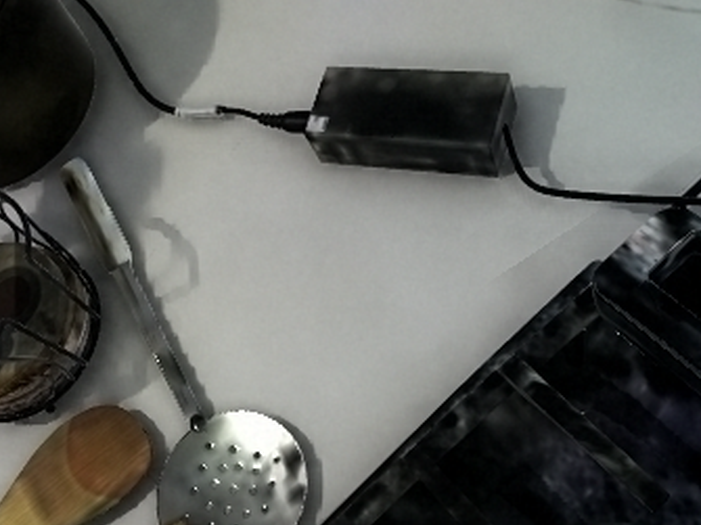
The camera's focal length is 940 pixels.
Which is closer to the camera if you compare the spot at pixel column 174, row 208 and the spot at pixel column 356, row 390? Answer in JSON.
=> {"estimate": "spot at pixel column 356, row 390"}
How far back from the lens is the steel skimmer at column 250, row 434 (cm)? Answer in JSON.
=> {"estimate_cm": 49.1}
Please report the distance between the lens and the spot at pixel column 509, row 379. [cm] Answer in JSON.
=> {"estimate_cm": 43.9}
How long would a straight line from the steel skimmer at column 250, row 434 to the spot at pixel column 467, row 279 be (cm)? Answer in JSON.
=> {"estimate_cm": 14.2}
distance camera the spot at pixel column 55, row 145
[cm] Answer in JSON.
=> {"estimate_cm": 62.2}
